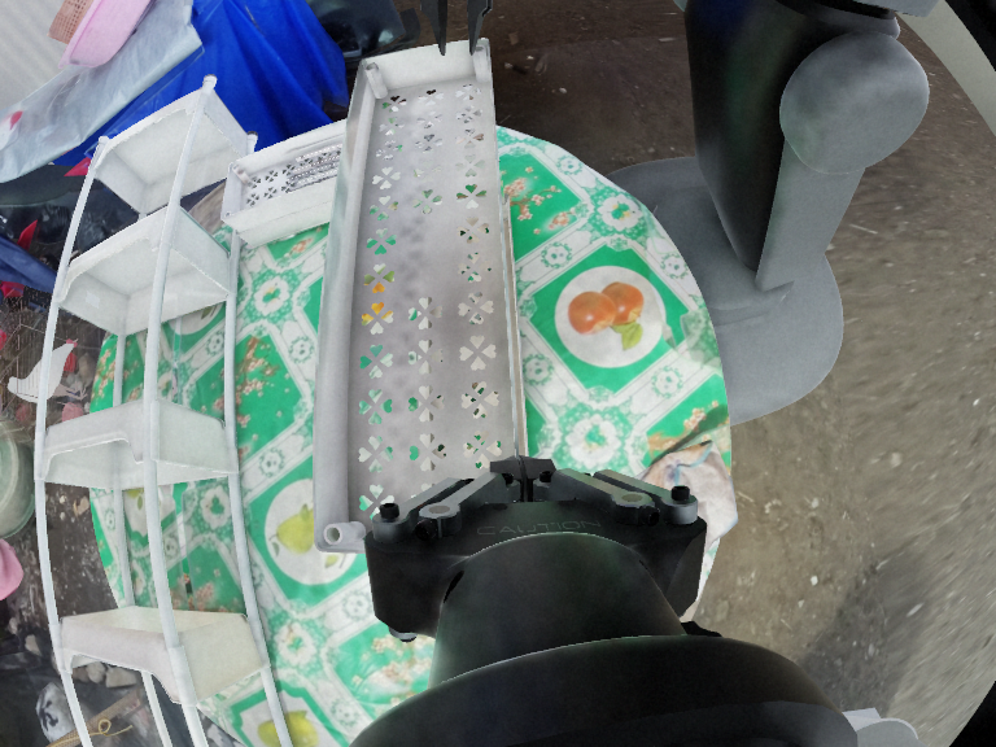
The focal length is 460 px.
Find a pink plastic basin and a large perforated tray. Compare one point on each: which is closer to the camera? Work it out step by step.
Pink plastic basin: at (99, 39), depth ≈ 53.4 cm
Large perforated tray: at (335, 492), depth ≈ 22.3 cm
Compare the depths: 22.3 < 53.4
Closer: large perforated tray
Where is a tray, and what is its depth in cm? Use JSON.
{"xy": [327, 134], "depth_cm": 50.0}
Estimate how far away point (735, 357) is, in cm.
70.9
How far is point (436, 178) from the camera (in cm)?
28.6
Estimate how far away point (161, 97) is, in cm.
73.9
